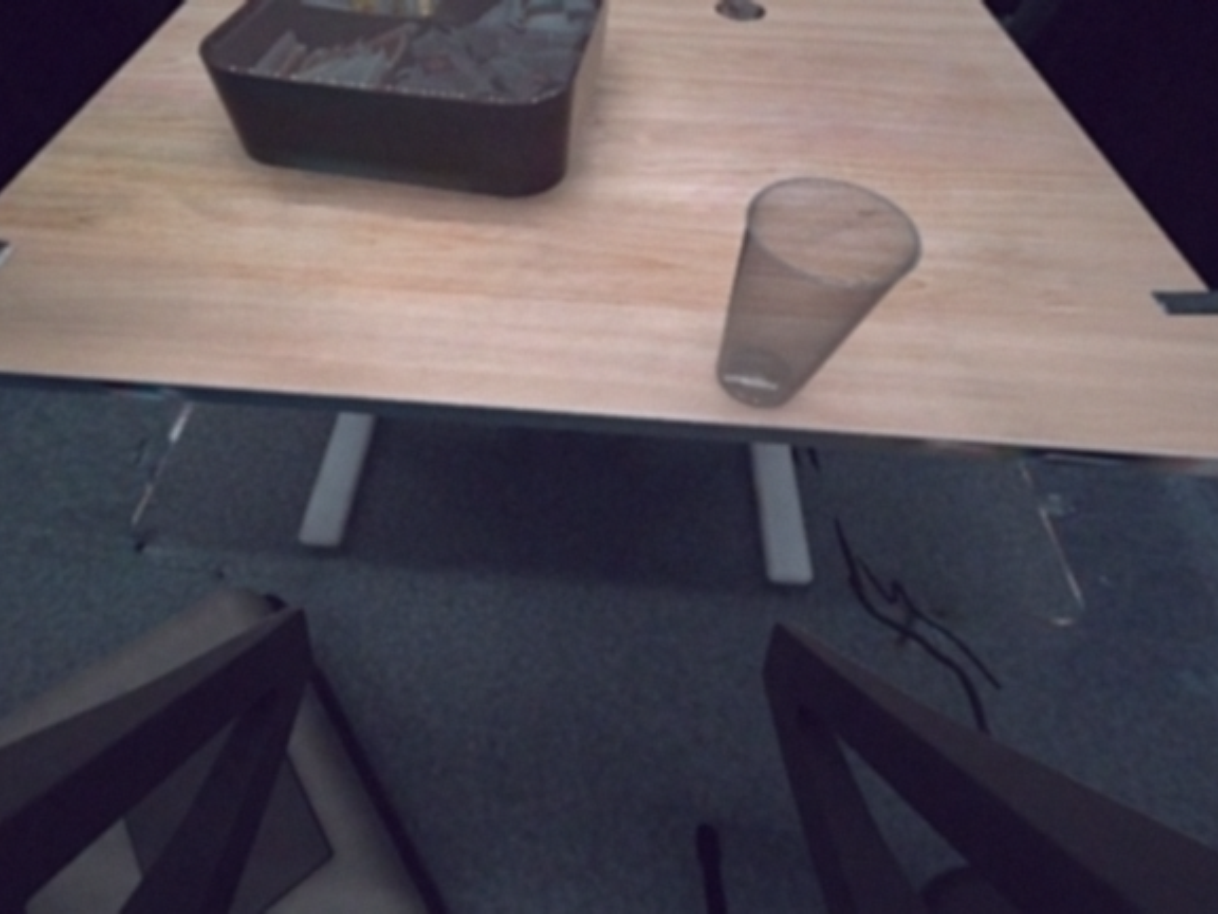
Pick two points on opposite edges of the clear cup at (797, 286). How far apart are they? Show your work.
Real size ≈ 6.3 cm
Endpoints: (744, 237), (850, 334)
Apparent size = √((850 - 744)² + (334 - 237)²) = 144 px
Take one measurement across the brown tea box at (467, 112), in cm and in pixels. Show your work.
Real size ≈ 25.1 cm
Endpoints: (241, 146), (591, 94)
Apparent size = √((591 - 241)² + (146 - 94)²) = 354 px
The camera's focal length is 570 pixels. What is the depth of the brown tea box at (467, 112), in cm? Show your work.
Distance from the camera = focal length · real size / apparent size = 570 · 25.1 / 354 = 40.4 cm
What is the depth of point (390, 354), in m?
0.323
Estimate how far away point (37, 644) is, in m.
0.833
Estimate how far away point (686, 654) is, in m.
0.835
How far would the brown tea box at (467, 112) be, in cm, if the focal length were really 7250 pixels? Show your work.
Distance from the camera = focal length · real size / apparent size = 7250 · 25.1 / 354 = 514.1 cm
